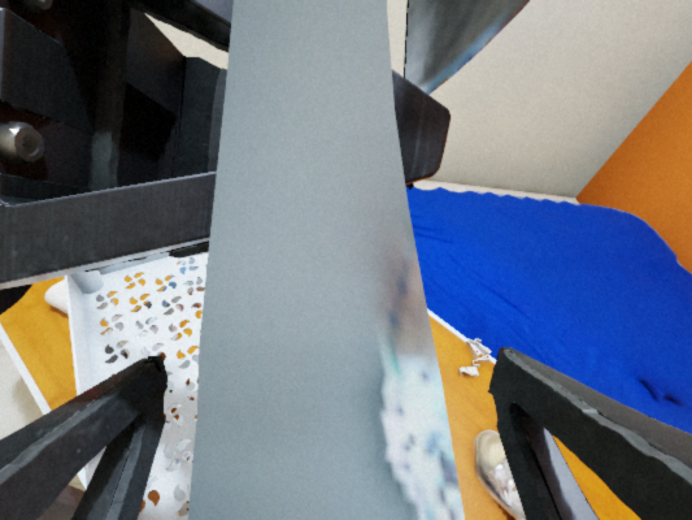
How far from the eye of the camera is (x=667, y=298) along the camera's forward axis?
4.936ft

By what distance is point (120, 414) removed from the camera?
72 mm

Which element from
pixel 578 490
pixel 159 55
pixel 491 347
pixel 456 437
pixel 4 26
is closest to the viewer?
pixel 4 26

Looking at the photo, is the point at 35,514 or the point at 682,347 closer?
the point at 35,514

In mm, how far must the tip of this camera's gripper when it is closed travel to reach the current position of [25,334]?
713

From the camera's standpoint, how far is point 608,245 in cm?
167.0

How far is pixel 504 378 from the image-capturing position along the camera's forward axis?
0.091 m

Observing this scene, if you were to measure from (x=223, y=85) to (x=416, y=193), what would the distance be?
164.4 cm

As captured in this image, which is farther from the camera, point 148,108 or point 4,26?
point 148,108

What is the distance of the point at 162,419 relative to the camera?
0.091 meters

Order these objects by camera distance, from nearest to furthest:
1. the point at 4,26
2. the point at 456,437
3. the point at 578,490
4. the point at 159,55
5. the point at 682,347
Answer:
the point at 4,26
the point at 578,490
the point at 159,55
the point at 456,437
the point at 682,347

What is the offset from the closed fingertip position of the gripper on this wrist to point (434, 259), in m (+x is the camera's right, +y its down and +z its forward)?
(0.354, -0.033, 1.334)

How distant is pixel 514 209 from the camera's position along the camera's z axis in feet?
5.698

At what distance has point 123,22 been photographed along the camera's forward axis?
5.9 cm

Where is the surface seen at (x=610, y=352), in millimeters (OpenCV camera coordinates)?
(900, 317, 1260)

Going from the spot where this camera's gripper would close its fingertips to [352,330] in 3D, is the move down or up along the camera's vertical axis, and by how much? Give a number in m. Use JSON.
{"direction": "up", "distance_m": 0.019}

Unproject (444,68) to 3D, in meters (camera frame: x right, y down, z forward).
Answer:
(0.031, -0.061, 0.113)

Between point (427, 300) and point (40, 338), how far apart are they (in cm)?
109.7

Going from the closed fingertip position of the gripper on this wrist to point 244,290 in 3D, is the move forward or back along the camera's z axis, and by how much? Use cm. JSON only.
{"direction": "back", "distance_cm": 4.1}

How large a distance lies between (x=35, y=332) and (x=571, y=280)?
1.696 metres

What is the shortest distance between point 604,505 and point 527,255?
1.118 m

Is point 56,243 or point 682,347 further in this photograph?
point 682,347

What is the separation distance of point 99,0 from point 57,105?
0.069 feet

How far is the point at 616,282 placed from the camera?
4.949ft

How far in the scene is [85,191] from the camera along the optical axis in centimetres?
5.9

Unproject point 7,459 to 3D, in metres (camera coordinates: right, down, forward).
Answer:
(-0.051, 0.030, 0.050)

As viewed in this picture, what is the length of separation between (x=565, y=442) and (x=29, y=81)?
10.6 centimetres
